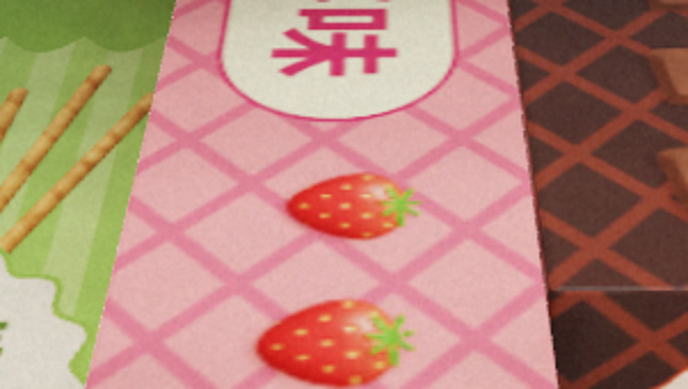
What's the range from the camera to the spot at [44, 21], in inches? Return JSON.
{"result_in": 8.8}
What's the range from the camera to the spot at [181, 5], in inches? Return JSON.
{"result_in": 5.9}
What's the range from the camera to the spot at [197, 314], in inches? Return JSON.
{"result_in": 4.4}
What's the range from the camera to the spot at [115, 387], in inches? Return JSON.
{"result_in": 4.2}
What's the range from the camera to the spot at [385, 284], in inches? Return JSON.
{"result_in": 4.5}
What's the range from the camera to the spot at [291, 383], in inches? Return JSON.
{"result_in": 4.2}
